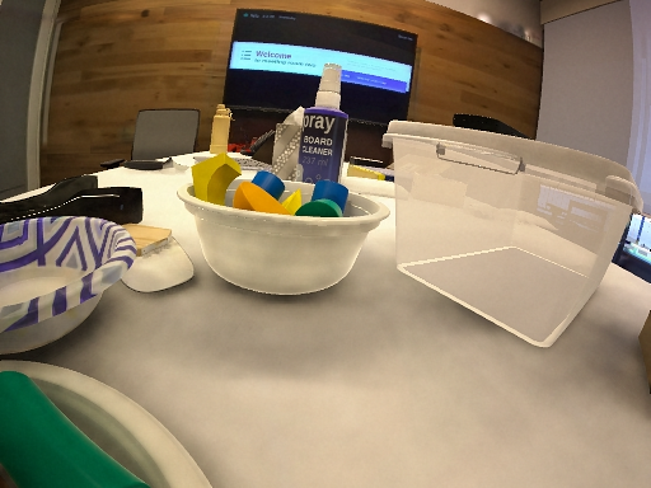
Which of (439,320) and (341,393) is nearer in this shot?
(341,393)

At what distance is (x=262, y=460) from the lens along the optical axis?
3.47 inches

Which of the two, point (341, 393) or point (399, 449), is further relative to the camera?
point (341, 393)

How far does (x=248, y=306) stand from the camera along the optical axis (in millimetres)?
185

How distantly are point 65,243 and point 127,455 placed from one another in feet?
0.572

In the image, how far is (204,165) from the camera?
21.6 cm

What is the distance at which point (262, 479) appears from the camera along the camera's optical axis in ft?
0.265

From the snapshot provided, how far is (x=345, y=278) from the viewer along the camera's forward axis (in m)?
0.246

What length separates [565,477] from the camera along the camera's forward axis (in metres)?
0.076

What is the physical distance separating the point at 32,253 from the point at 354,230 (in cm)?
22.5

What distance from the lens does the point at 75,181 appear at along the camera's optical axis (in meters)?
0.317

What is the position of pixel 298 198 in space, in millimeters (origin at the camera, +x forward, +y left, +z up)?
(265, 23, 38)

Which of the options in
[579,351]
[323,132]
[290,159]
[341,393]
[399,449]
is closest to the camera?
[399,449]

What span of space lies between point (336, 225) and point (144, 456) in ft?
0.456

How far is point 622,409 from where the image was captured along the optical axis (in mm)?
105

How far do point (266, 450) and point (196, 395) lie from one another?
3.8 cm

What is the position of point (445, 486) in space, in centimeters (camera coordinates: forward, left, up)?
(8.2, -4.1, -8.3)
